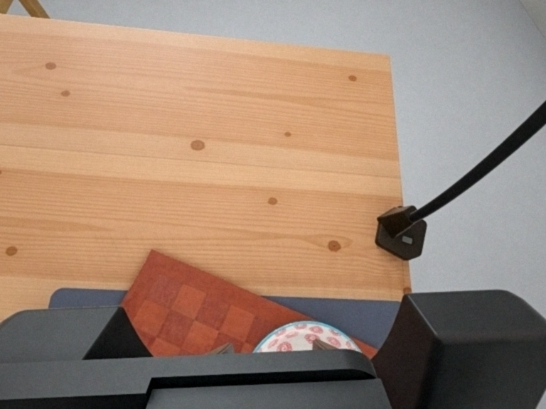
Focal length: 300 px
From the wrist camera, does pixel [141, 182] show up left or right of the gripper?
left

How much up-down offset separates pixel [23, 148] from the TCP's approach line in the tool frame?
0.042 meters up

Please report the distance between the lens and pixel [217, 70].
0.420 meters

